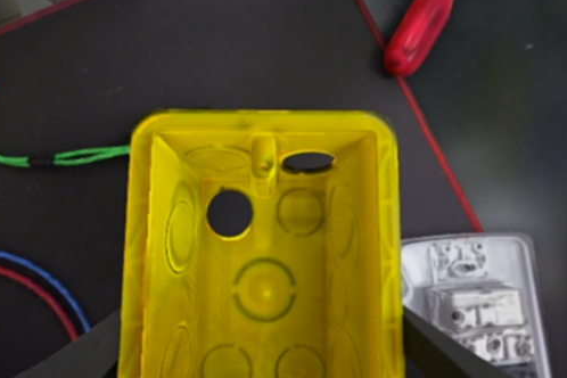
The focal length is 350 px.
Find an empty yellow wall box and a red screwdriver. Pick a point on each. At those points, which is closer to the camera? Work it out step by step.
Empty yellow wall box: at (194, 309), depth ≈ 13.1 cm
Red screwdriver: at (421, 31), depth ≈ 21.7 cm
Comparison: 13.1 < 21.7
Answer: empty yellow wall box
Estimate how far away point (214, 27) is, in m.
0.242
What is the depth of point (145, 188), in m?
0.097
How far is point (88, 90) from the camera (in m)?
0.237
